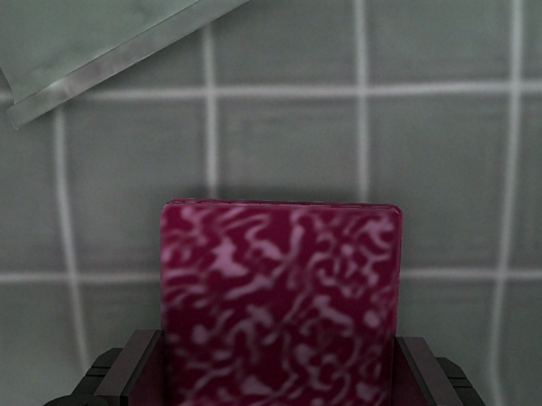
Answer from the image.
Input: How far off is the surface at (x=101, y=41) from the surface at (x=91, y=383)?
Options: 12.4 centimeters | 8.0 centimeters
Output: 8.0 centimeters
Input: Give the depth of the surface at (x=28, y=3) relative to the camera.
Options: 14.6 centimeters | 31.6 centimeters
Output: 14.6 centimeters
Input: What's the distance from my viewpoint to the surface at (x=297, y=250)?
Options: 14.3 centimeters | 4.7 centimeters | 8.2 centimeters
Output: 14.3 centimeters
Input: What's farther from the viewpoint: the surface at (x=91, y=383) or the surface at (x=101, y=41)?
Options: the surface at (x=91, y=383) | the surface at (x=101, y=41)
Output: the surface at (x=101, y=41)
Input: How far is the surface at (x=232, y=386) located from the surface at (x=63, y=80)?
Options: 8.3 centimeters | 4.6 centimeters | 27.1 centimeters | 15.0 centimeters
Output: 8.3 centimeters
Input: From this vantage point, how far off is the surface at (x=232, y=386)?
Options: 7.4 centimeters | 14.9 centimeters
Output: 14.9 centimeters
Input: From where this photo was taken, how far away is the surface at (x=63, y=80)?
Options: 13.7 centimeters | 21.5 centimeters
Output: 13.7 centimeters
